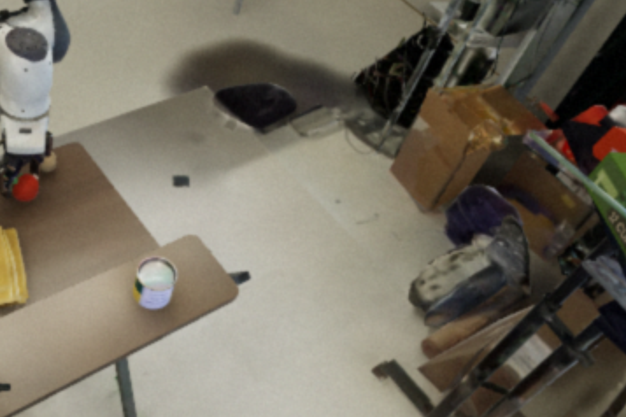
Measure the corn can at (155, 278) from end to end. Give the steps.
True size: about 8.2 cm
Edges: (150, 308), (160, 257)
Apparent size = sqrt((160 - 150)^2 + (308 - 257)^2) = 52 px
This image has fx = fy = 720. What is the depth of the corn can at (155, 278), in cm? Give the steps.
Depth = focal length * true size / apparent size = 720 * 8.2 / 52 = 113.5 cm
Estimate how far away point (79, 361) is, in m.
1.073
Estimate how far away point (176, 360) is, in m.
2.048
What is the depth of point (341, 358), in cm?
216.5
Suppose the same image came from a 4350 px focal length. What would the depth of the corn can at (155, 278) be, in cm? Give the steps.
Depth = focal length * true size / apparent size = 4350 * 8.2 / 52 = 686.0 cm
